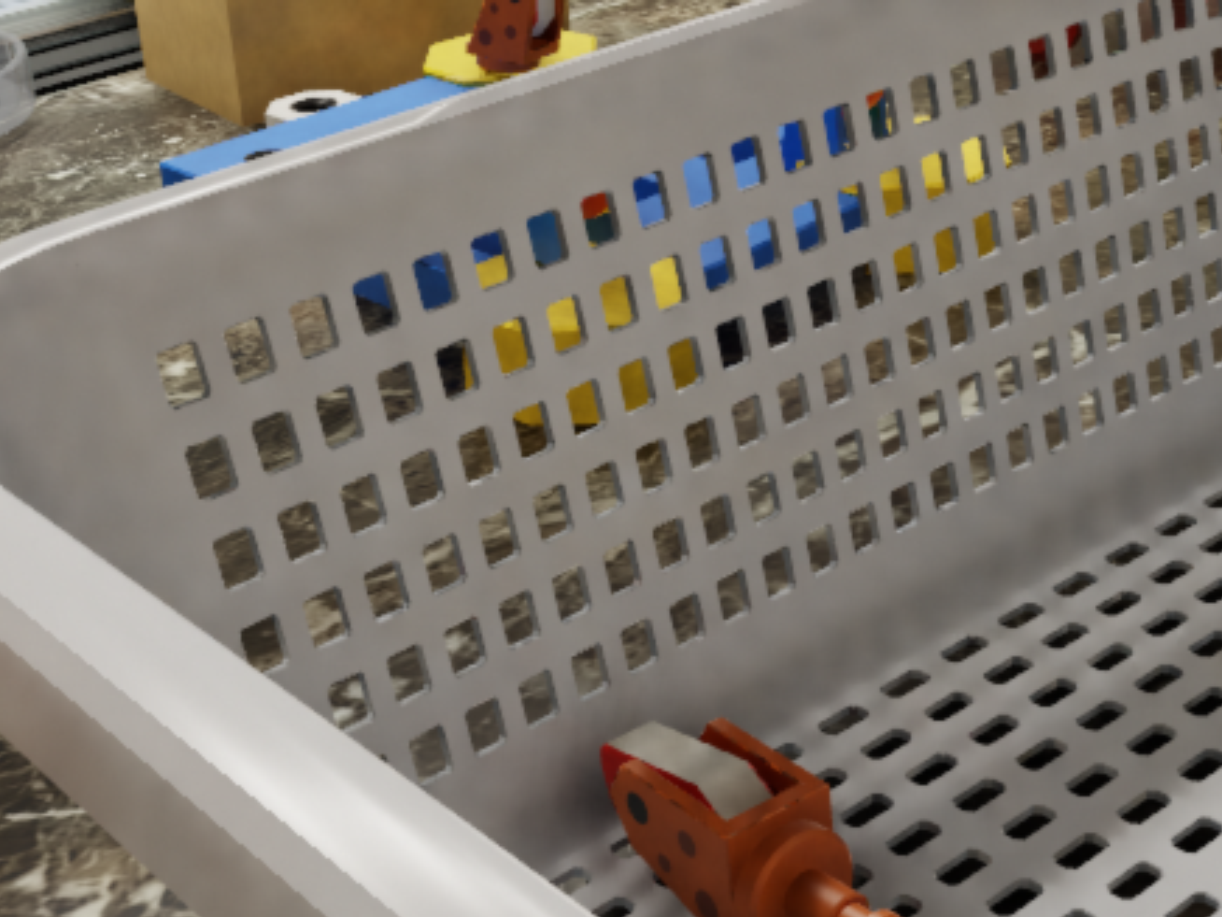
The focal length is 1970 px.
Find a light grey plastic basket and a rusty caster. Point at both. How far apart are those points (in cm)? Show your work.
Light grey plastic basket: pixel (68, 517), depth: about 24.5 cm
Rusty caster: pixel (777, 814), depth: about 26.8 cm
Offset across the image: about 10.1 cm
Depth offset = 26.8 - 24.5 = 2.3 cm
Total distance = sqrt(offset across the image^2 + depth offset^2) = sqrt(10.1^2 + 2.3^2) = 10.4 cm
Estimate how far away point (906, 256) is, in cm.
48.5
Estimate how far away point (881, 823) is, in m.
0.295
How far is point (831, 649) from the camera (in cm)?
33.1
